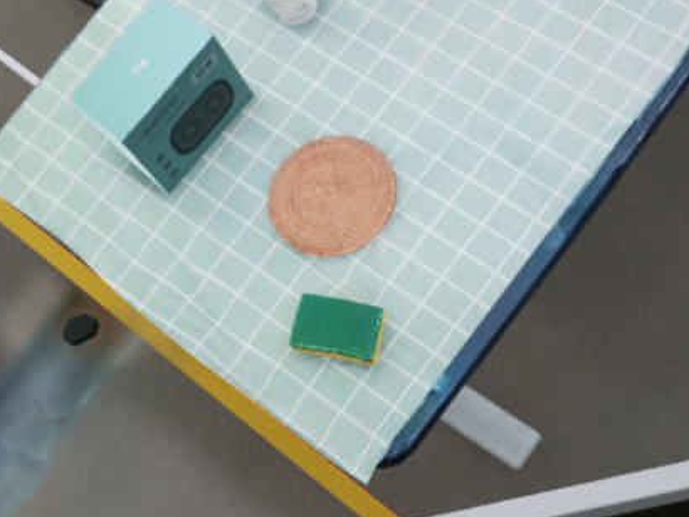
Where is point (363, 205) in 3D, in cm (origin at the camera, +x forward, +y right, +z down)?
(157.4, 2.3, -6.2)

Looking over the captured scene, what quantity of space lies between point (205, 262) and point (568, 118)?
0.462 meters

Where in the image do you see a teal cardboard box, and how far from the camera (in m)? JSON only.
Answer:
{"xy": [182, 69], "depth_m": 1.529}

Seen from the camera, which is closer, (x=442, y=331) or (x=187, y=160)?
(x=442, y=331)

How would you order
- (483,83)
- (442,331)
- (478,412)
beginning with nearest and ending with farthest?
(442,331)
(483,83)
(478,412)

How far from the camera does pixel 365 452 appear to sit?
1.472m

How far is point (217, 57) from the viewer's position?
156.7 cm

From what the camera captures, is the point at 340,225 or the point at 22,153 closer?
the point at 340,225

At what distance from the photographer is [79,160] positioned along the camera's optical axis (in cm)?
170.6

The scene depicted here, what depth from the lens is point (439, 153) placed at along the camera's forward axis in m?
1.583

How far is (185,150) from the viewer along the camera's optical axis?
5.333ft

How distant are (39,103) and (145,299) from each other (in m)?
0.336

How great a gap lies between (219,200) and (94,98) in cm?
20.0

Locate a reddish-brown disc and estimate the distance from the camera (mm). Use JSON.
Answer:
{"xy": [313, 212], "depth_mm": 1588}

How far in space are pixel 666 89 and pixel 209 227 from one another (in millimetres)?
562

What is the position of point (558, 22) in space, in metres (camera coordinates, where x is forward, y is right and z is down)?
(1.606, 0.256, -0.282)

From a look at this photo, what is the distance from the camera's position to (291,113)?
1.653m

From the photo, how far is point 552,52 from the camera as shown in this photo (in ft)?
5.230

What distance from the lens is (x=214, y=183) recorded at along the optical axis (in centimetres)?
164.4
